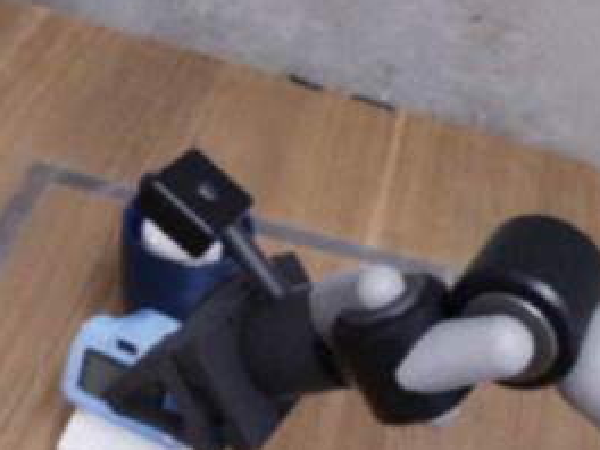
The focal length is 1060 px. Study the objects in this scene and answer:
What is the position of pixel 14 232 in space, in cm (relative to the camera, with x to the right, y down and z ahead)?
(-20.3, 0.7, 83.1)

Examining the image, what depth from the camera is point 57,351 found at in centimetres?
75.3

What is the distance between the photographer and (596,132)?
3.364 feet

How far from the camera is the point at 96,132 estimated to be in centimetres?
93.6

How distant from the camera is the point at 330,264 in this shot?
86.4 centimetres

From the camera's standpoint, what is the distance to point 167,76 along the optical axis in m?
1.018

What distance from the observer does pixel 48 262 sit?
814 millimetres

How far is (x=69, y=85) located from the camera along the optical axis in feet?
3.213

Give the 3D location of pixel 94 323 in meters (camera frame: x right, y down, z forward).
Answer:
(-0.109, 0.055, 0.606)

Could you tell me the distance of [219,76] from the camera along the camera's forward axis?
1.034 m

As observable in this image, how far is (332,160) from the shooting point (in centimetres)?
96.9
